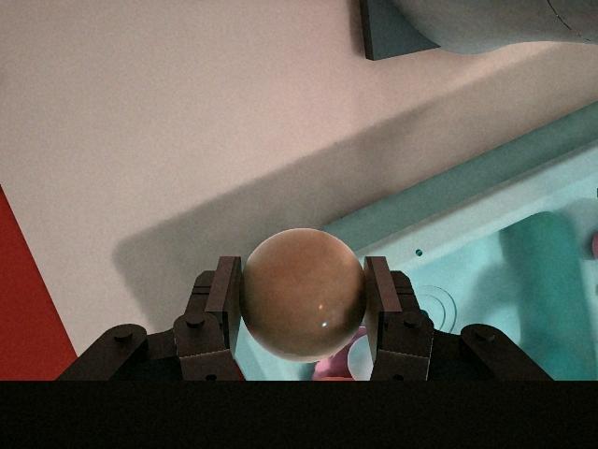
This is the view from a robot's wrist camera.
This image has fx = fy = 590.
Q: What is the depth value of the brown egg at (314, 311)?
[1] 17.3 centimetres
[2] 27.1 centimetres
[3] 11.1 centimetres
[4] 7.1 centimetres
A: 1
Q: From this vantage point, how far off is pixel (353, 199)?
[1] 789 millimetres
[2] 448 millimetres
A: 2
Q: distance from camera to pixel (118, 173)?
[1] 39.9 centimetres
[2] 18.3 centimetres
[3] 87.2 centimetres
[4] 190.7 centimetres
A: 1
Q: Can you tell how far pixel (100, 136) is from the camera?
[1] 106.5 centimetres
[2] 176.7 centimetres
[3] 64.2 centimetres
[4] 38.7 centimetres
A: 4
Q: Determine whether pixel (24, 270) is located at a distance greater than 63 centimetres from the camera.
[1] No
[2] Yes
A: 1
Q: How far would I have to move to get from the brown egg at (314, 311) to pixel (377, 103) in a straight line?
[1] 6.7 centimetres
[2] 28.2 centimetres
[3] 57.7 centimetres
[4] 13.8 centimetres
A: 2
